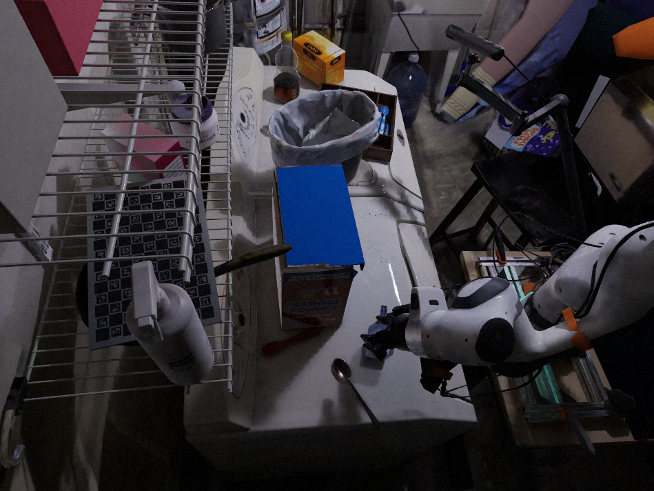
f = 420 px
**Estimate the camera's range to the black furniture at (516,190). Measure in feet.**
5.7 feet or so.

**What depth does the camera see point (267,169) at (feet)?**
Roughly 4.5 feet from the viewpoint.

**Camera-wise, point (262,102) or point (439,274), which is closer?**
Point (262,102).

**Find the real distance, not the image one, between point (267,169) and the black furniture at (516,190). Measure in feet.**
Around 3.5 feet.

